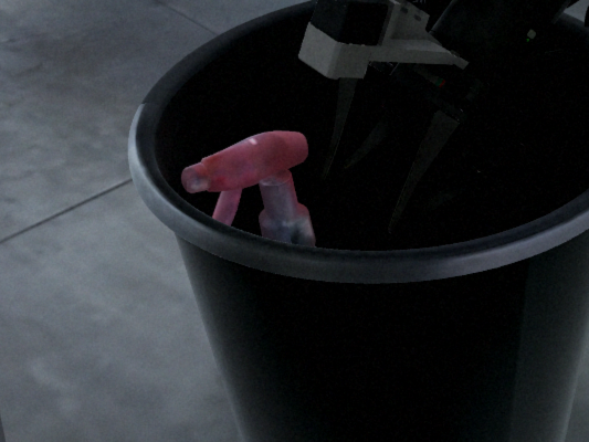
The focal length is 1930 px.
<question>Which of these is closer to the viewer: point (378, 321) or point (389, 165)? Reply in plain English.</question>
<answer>Weighing point (378, 321) against point (389, 165) for camera distance, the nearer is point (378, 321).</answer>
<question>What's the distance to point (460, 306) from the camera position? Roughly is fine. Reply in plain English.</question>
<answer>The distance from the camera to point (460, 306) is 104 cm.</answer>
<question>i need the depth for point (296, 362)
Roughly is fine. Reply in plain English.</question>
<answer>The camera's distance to point (296, 362) comes out to 108 cm.</answer>
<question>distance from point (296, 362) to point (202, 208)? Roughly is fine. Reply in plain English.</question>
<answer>The distance of point (296, 362) from point (202, 208) is about 16 cm.</answer>
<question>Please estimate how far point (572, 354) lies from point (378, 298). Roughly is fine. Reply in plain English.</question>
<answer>The actual distance between point (572, 354) and point (378, 298) is close to 16 cm.</answer>
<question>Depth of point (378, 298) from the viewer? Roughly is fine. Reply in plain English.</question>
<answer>The camera's distance to point (378, 298) comes out to 103 cm.</answer>
